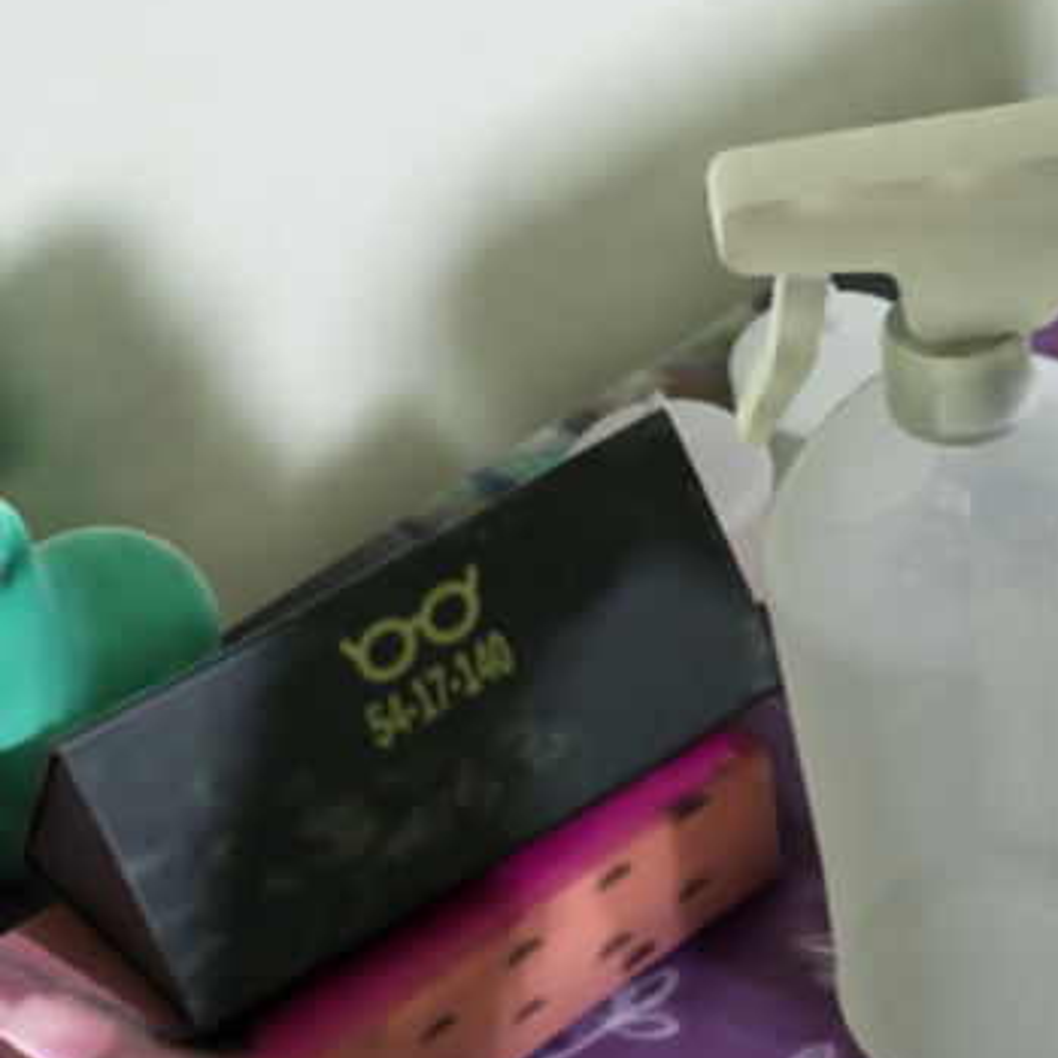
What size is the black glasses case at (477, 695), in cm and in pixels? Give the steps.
Physical span ~ 16.9 cm
Endpoints: (76, 915), (733, 555)
Span in pixels = sqrt((733 - 76)**2 + (915 - 555)**2) = 749 px
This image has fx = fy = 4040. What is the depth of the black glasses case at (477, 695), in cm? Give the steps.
Depth = focal length * physical span / span in pixels = 4040 * 16.9 / 749 = 91.2 cm
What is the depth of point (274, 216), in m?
1.026
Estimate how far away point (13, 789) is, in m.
0.953
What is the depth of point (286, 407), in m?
1.061
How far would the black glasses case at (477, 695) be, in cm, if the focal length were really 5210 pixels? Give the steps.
Depth = focal length * physical span / span in pixels = 5210 * 16.9 / 749 = 117.6 cm
